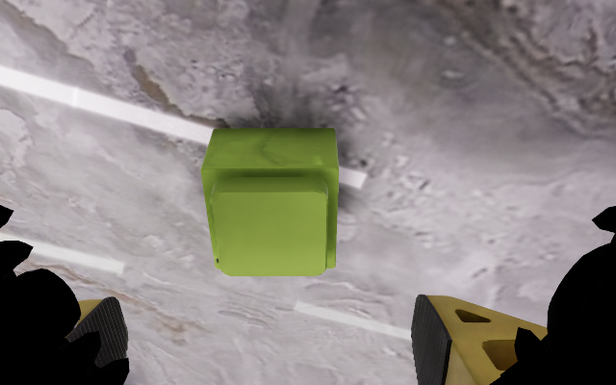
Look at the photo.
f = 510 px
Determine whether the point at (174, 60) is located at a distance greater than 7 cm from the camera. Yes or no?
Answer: yes
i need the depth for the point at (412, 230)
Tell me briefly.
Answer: Around 15.2 cm.
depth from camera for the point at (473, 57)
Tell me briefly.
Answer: Approximately 12.1 cm.
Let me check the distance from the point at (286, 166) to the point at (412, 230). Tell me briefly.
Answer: The distance is about 5.3 cm.
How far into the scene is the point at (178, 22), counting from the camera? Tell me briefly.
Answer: Approximately 11.6 cm.
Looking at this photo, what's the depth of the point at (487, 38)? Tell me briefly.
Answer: Approximately 11.9 cm.
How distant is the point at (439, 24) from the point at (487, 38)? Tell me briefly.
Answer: About 1.2 cm, straight-line.
